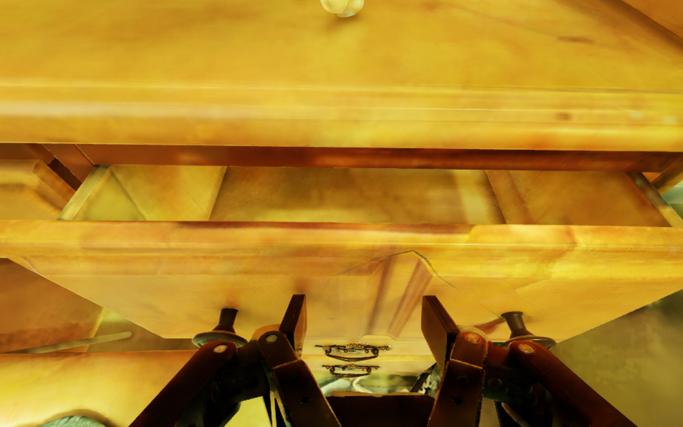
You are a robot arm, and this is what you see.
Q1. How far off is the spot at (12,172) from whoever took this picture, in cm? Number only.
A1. 16.6

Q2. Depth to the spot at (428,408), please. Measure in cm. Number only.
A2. 8.5

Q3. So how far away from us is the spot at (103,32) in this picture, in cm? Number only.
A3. 15.6

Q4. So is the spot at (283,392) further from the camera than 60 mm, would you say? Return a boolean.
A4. true

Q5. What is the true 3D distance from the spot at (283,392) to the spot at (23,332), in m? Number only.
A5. 0.877

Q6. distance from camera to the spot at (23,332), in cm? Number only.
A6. 62.4

